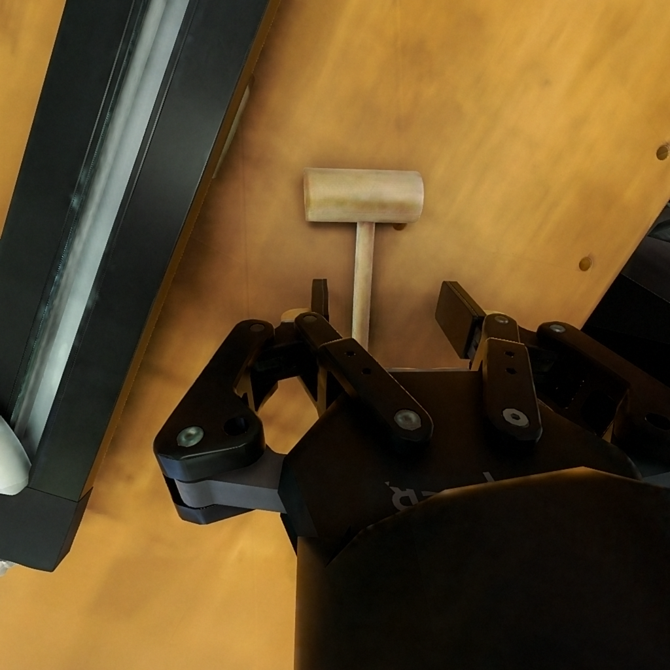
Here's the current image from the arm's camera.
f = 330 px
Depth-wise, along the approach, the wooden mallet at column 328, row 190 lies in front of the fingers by three centimetres.
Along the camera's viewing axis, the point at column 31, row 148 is fourteen centimetres out.
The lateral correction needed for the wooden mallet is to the left.
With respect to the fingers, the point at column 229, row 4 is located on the left.
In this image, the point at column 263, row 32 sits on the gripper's left.
